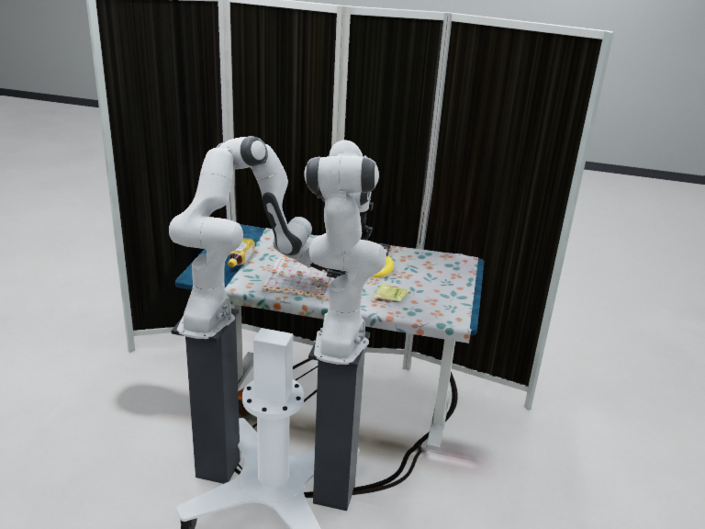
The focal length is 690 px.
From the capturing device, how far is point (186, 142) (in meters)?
3.150

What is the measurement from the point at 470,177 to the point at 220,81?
1.183 metres

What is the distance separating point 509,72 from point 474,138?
310mm

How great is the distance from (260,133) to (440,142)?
32.05 inches

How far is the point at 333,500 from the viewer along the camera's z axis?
270.0 centimetres

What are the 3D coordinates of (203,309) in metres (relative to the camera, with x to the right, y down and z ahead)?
(-0.519, 0.155, 2.397)

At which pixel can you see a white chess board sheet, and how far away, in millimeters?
(300, 283), 2775 millimeters

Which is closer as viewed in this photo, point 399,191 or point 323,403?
point 323,403

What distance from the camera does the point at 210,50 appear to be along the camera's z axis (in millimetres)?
2990

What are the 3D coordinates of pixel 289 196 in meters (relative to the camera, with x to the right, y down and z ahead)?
(-0.294, -0.319, 3.217)

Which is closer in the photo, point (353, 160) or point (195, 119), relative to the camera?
point (353, 160)

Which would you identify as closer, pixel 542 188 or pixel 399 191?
pixel 542 188

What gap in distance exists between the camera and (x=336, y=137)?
3003 mm

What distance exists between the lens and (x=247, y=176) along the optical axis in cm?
324.4

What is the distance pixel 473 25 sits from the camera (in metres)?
2.725

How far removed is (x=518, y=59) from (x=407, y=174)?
68.2cm

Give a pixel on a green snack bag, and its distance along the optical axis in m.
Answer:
(392, 293), 2.696 m

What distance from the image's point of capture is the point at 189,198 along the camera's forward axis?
327.6 cm

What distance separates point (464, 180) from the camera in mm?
3007
